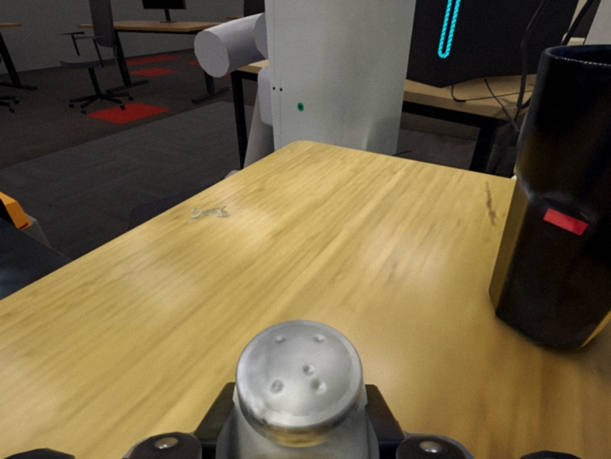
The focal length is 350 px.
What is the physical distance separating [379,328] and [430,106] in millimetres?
1007

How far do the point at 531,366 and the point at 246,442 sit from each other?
15.3 cm

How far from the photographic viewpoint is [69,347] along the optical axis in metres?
0.183

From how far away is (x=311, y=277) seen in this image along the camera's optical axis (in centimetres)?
22.7

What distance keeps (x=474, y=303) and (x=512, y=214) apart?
0.192 ft

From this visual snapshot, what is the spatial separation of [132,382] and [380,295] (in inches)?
5.49

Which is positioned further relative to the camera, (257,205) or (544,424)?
(257,205)

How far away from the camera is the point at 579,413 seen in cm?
15.0

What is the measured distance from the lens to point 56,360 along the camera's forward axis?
17.7 cm

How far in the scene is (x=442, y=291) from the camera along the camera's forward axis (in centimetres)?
21.4

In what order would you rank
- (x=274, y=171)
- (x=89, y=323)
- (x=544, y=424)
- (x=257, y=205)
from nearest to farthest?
(x=544, y=424), (x=89, y=323), (x=257, y=205), (x=274, y=171)

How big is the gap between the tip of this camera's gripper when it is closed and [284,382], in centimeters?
3.3

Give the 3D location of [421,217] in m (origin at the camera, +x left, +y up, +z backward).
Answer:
(-0.095, 0.009, -0.287)

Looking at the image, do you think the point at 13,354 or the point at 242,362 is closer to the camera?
the point at 242,362

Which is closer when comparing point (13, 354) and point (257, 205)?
point (13, 354)

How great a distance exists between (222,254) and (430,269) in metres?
0.142

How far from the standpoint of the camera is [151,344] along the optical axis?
184 millimetres

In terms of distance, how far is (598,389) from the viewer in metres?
0.159

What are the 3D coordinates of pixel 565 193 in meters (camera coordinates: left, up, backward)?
(-0.102, 0.014, -0.137)

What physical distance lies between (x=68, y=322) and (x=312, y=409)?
0.599 feet

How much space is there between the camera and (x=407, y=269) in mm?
232

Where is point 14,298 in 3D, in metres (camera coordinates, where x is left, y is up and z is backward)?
(0.178, -0.042, -0.215)

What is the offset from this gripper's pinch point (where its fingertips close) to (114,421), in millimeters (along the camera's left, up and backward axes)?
(81, -25, -46)

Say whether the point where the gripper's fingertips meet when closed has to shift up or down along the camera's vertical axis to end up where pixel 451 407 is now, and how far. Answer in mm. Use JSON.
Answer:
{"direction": "down", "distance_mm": 21}

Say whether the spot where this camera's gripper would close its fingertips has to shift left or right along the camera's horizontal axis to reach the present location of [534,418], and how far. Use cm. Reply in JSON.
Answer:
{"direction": "right", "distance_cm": 9.9}

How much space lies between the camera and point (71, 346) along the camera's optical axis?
18.4 cm

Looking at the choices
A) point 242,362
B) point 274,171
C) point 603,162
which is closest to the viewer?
point 242,362
